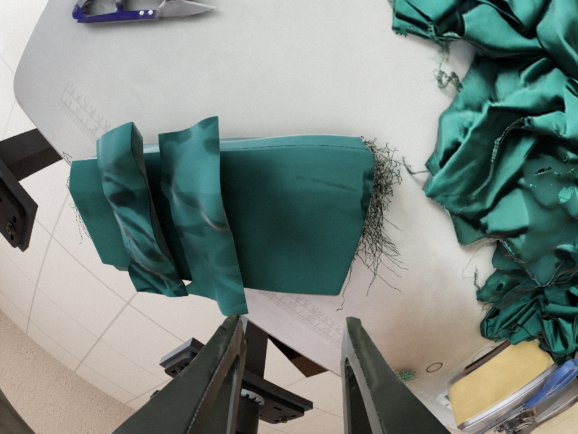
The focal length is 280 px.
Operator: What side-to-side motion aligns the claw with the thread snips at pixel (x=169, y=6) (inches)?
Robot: 3.4 inches to the left.
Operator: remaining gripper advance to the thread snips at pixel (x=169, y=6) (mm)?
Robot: Looks like 123 millimeters.
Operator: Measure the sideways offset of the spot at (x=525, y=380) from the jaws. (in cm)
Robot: My estimate is 30.3 centimeters to the right.
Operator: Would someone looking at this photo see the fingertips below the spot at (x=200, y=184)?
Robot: Yes.
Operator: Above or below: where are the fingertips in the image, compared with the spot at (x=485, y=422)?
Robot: In the image, the fingertips are above the spot at (x=485, y=422).
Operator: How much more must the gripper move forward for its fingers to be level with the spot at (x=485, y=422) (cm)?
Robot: Estimated 0.9 centimeters.
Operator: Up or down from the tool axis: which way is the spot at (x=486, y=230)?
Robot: Move the gripper down.
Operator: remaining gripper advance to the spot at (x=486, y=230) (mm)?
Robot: That'd be 95 millimeters.
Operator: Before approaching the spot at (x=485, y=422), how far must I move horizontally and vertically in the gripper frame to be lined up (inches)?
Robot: It's 10.8 inches to the right and 11.3 inches down in the gripper's frame.
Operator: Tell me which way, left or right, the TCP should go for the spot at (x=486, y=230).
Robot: right
